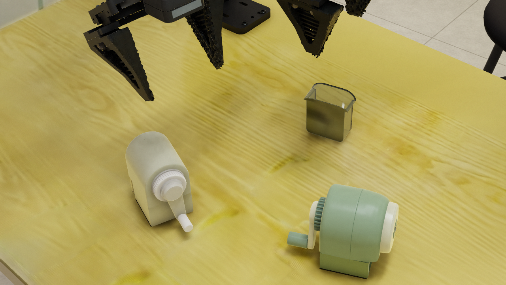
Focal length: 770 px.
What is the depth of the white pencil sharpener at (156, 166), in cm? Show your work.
True span ~ 9.5 cm
Edges: (147, 132), (171, 219)
Span in pixels = sqrt((171 - 147)**2 + (219 - 132)**2) = 90 px
Distance = focal length * true span / span in pixels = 770 * 9.5 / 90 = 81.3 cm
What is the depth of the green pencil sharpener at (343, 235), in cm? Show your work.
True span ~ 9.5 cm
Edges: (319, 267), (377, 192)
Span in pixels = sqrt((377 - 319)**2 + (267 - 192)**2) = 95 px
Distance = focal length * true span / span in pixels = 770 * 9.5 / 95 = 77.0 cm
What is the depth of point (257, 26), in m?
1.10
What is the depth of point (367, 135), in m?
0.91
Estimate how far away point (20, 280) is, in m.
0.76
